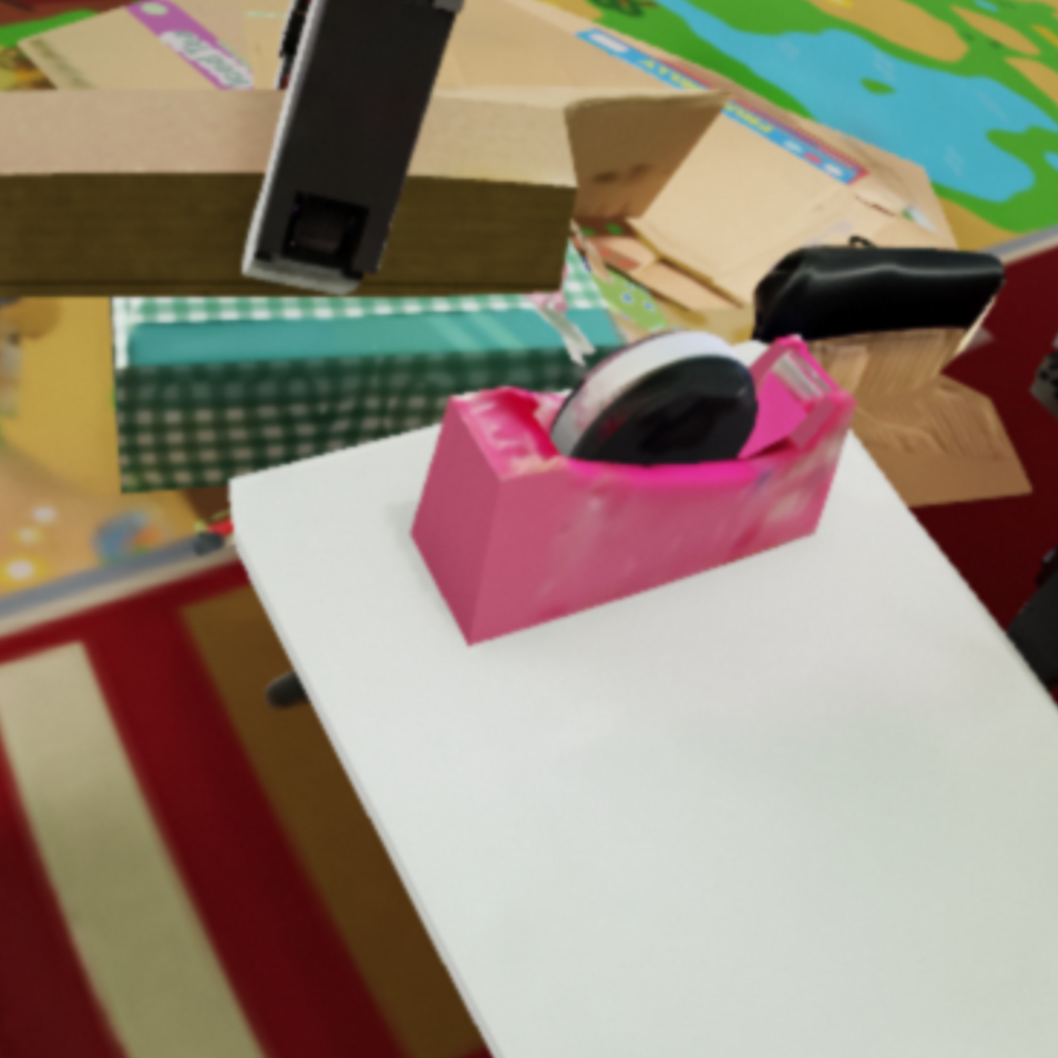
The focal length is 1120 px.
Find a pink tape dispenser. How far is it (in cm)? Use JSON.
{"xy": [500, 482], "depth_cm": 37.3}
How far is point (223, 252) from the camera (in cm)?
42.4
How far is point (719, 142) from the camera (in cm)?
116.8
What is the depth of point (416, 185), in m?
0.412
